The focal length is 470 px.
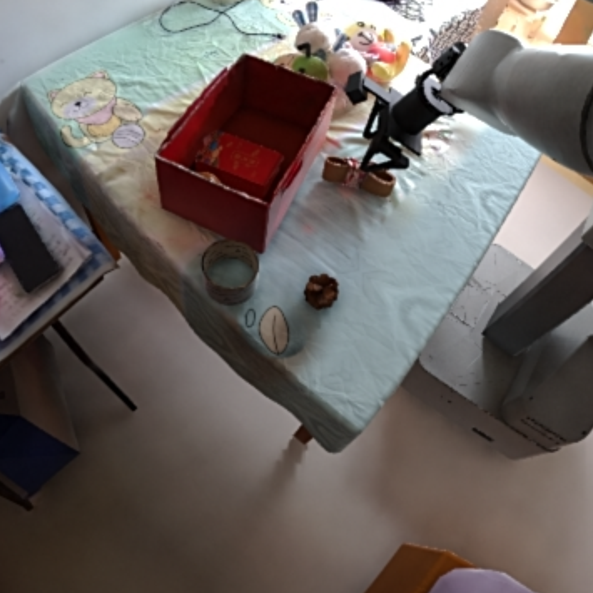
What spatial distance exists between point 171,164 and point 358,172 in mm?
307

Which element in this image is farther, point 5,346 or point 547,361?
point 547,361

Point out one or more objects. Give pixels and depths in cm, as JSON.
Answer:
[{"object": "paper sheets", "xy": [9, 301], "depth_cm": 61.8}, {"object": "large red cardboard box", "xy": [263, 104], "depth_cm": 80.5}]

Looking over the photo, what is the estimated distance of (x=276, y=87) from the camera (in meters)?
0.759

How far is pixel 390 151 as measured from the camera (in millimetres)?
620

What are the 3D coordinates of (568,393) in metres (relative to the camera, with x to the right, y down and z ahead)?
(0.644, 0.276, 1.015)

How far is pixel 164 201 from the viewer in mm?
690

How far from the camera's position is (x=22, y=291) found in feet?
2.062

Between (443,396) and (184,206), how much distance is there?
0.882m

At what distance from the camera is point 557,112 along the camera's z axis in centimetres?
28.6

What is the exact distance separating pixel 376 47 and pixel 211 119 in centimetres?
40.6

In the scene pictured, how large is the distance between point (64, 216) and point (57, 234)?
0.143ft

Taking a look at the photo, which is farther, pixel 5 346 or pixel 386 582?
pixel 386 582

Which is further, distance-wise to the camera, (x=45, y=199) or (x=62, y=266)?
(x=45, y=199)

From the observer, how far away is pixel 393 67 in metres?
0.866

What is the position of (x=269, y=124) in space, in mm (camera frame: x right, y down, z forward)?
(-51, -309, 811)

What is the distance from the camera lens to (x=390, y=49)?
2.900ft

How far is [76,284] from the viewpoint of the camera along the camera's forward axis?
65.5cm
